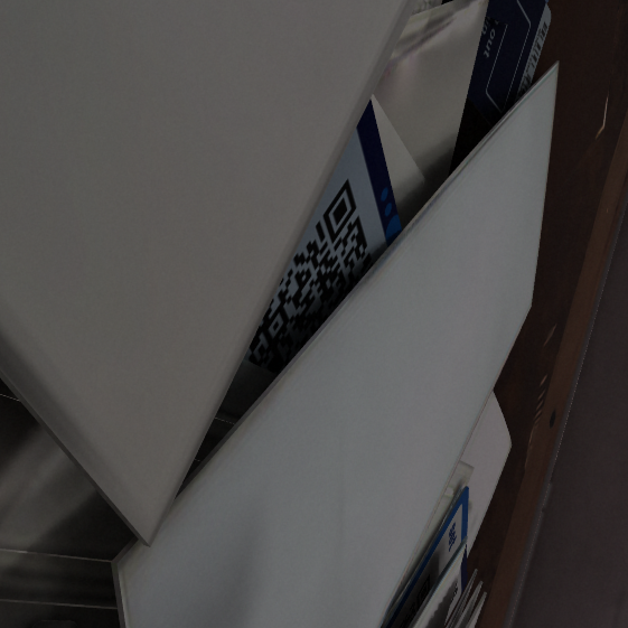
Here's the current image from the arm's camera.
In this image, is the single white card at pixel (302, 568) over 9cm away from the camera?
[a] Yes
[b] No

[a] Yes

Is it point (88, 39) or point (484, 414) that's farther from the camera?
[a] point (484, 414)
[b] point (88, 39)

[a] point (484, 414)

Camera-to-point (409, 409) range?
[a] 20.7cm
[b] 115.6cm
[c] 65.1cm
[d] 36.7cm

[a] 20.7cm

